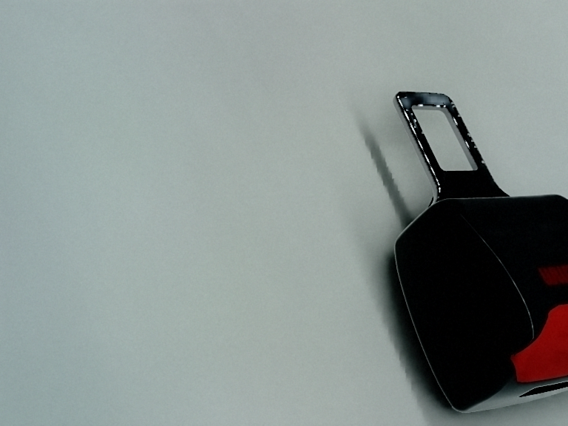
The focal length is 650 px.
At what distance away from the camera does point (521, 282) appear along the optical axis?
13.7 cm

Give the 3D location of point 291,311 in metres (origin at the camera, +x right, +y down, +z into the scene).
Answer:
(0.002, 0.022, 0.148)

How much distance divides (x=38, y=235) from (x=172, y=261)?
28 mm

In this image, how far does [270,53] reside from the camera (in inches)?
7.65

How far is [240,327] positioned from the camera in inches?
5.53

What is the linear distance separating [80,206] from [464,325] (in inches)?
3.42

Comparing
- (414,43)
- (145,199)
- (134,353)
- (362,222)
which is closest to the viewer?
(134,353)

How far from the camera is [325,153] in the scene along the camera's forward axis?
0.591 feet

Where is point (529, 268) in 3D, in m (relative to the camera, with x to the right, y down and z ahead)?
(0.053, 0.012, 0.140)

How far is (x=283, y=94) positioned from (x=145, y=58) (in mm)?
40

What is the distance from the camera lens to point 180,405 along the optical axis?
0.126m

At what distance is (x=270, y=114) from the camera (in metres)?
0.180

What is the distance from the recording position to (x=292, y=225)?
162 mm

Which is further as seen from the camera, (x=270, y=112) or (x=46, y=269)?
(x=270, y=112)

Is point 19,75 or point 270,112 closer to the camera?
point 19,75

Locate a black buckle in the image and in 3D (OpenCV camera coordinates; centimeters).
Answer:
[516, 335], at (4.7, 2.5, 13.2)

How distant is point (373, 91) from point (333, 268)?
70 millimetres

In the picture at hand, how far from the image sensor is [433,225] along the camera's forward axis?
0.152 meters
